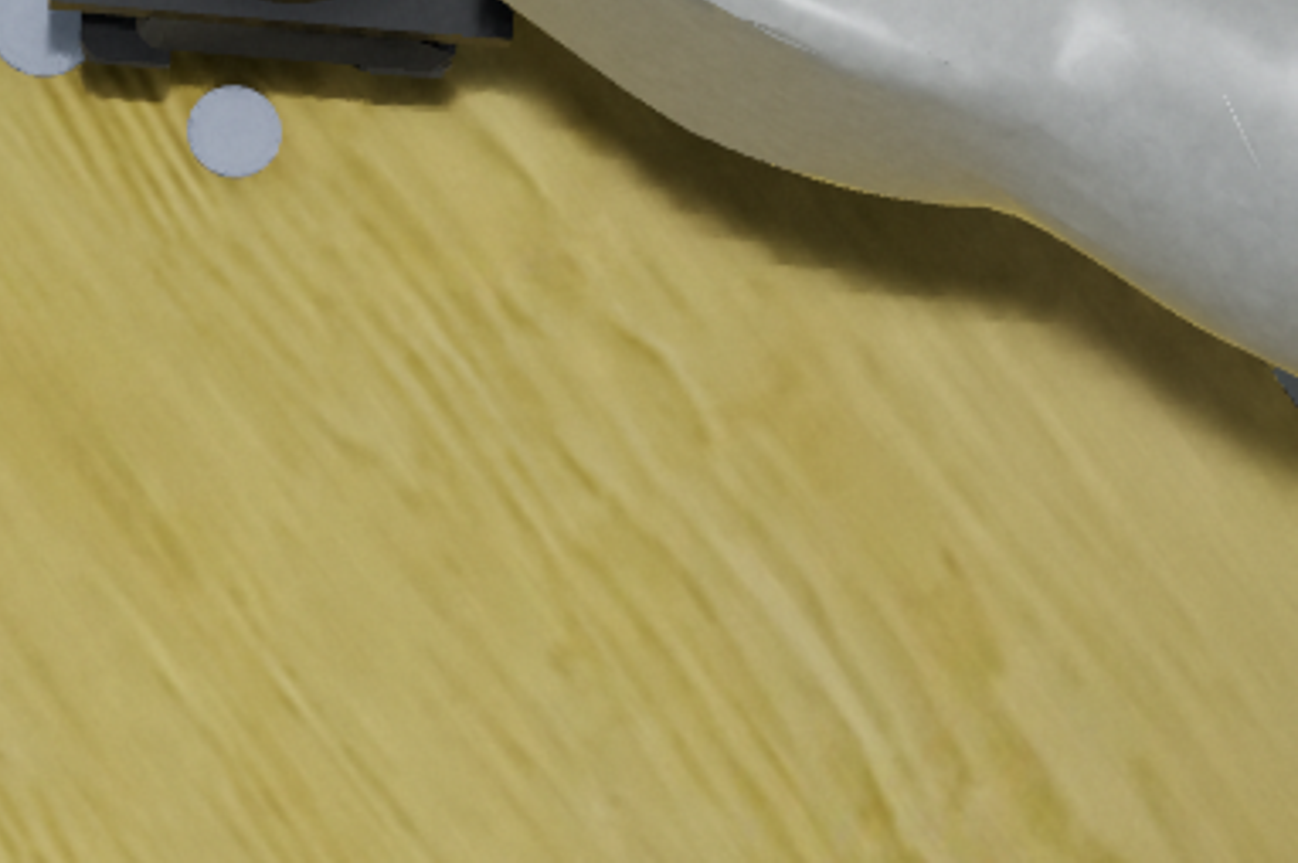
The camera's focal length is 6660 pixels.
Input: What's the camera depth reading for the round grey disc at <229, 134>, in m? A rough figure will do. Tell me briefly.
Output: 1.6 metres.
